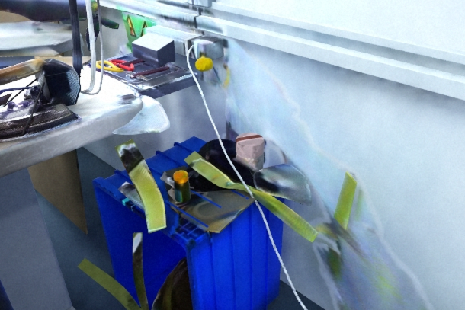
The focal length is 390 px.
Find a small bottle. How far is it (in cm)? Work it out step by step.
Position in the image: (181, 177)
Edges: (180, 170), (183, 202)
Size in pixels = sqrt((183 - 180)^2 + (202 - 170)^2) = 32 px
Physical size ≈ 8.7 cm
Depth = focal length * physical size / size in pixels = 390 * 8.7 / 32 = 106.0 cm
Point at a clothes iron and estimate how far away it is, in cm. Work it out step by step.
Position in the image: (57, 95)
Edges: (13, 65), (29, 136)
Size in pixels = sqrt((29 - 13)^2 + (136 - 65)^2) = 73 px
Physical size ≈ 14.5 cm
Depth = focal length * physical size / size in pixels = 390 * 14.5 / 73 = 77.5 cm
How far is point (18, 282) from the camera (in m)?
1.127
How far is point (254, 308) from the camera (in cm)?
129.1
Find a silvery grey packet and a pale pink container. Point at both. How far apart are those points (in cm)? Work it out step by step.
Silvery grey packet: at (292, 186), depth ≈ 111.8 cm
Pale pink container: at (251, 142), depth ≈ 110.8 cm
Difference in the image plane ≈ 17.0 cm
Depth difference = 111.8 - 110.8 = 1.0 cm
Total distance = sqrt(difference in the image plane^2 + depth difference^2) = sqrt(17.0^2 + 1.0^2) = 17.0 cm
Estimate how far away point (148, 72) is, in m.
1.118
